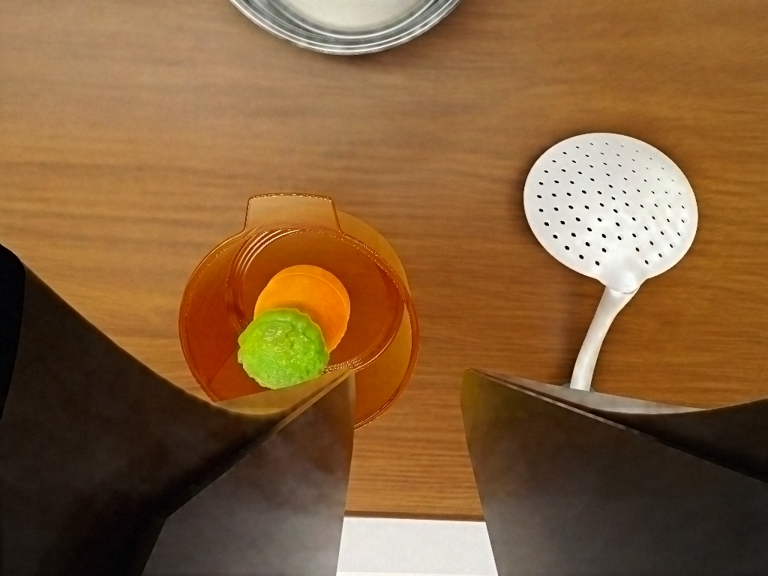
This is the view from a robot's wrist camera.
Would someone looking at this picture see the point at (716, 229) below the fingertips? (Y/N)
N.
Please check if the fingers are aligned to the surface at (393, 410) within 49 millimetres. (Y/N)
N
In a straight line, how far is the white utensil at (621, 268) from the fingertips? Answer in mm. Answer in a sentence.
That's about 87 millimetres.
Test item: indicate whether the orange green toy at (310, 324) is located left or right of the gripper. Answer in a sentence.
That's left.
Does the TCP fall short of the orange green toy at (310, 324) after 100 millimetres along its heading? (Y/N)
N
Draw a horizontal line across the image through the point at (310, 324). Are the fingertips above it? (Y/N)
N.
